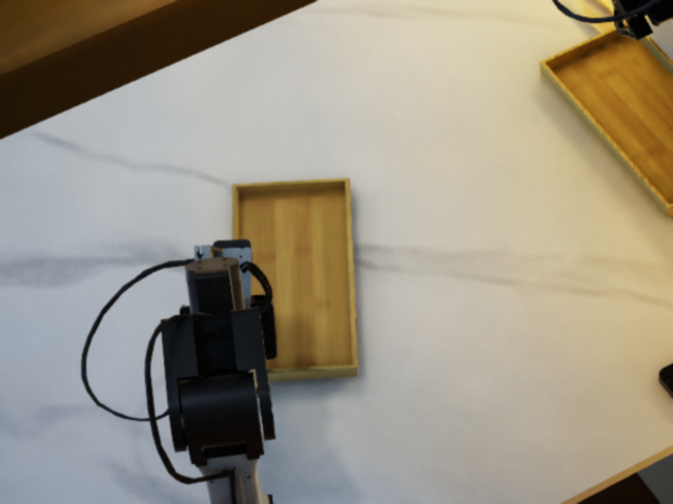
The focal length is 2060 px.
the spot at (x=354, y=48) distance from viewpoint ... 2.62 meters.
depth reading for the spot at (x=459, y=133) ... 2.53 meters.
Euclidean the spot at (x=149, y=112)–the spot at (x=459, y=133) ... 0.39 meters.
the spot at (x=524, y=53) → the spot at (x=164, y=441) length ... 0.71 meters.
